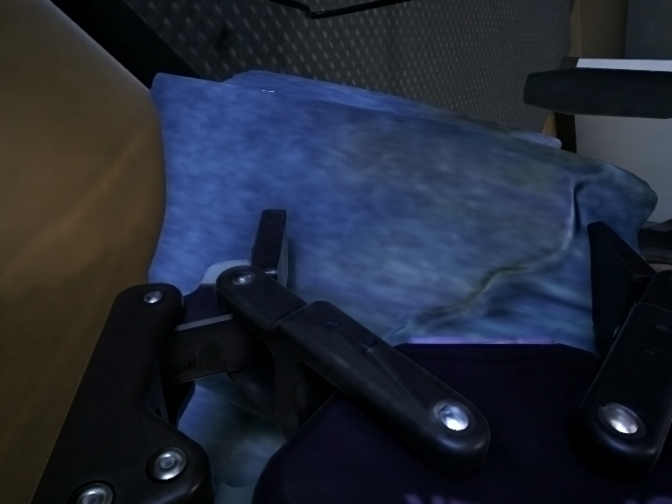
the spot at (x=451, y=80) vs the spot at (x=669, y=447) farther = the spot at (x=451, y=80)
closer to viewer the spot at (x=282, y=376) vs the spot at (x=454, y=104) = the spot at (x=282, y=376)
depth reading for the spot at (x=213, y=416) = 6.6 inches
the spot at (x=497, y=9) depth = 64.1 inches
